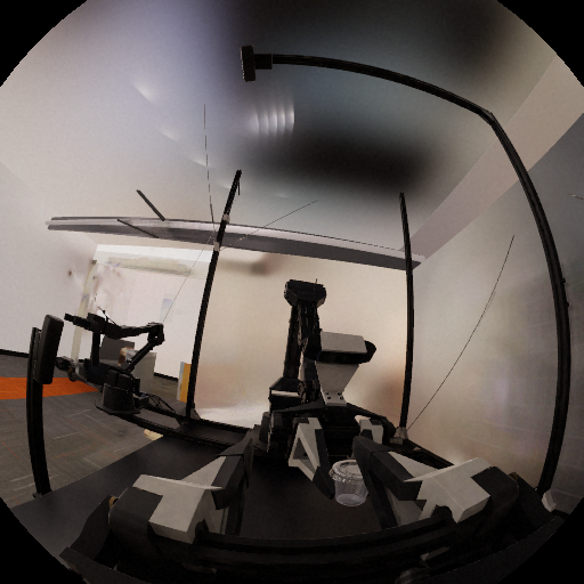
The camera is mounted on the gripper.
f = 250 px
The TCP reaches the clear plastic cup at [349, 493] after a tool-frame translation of 4.2 cm right, 7.8 cm down and 2.9 cm forward.
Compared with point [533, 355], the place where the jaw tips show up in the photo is lower.
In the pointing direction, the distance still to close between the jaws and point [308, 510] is 17.2 cm.
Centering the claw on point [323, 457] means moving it 2.3 cm right and 6.6 cm down.
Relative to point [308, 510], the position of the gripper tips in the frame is higher.
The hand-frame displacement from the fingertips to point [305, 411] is 0.9 cm right, 5.0 cm down and 14.0 cm forward.
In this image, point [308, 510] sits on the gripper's right.
